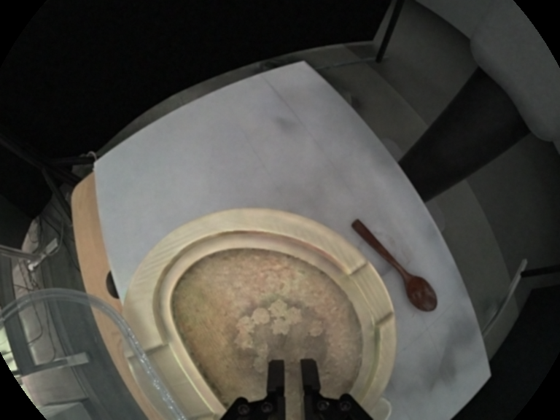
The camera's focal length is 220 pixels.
how far away is the brown wooden spoon at (420, 286) from the camera in this shot
1) 25.7 cm 2) 39.2 cm 3) 16.8 cm
1) 25.7 cm
From this vantage point, how far off is the spot at pixel (177, 287)?
1) 13.1 cm 2) 6.3 cm
1) 13.1 cm
Work out where to send the fingers, relative to themselves, to reach the spot at pixel (472, 142).
1) 29.0 cm left / 13.7 cm down / 18.2 cm forward 2) 29.0 cm right / 13.7 cm down / 18.2 cm forward 3) 29.0 cm right / 13.7 cm up / 18.2 cm forward 4) 29.0 cm left / 13.7 cm up / 18.2 cm forward
3) 29.0 cm right / 13.7 cm up / 18.2 cm forward
how far is the spot at pixel (220, 242) in front of gripper along the direction its pointing
1) 3.0 cm 2) 5.4 cm
2) 5.4 cm
How do I reposition the tool tip sideways and up or down so it's aimed at the spot at pixel (220, 242)?
1) 4.5 cm right / 4.7 cm down 2) 4.5 cm left / 4.7 cm down 3) 4.5 cm right / 4.7 cm up 4) 4.5 cm left / 4.7 cm up
4) 4.5 cm left / 4.7 cm up
vertical offset of the spot at pixel (177, 287) from the tool axis in the gripper's frame in cm?
1.7 cm up
Should the end effector go left or right so it's aligned with the brown wooden spoon at (420, 286)?
1) right 2) left
1) right
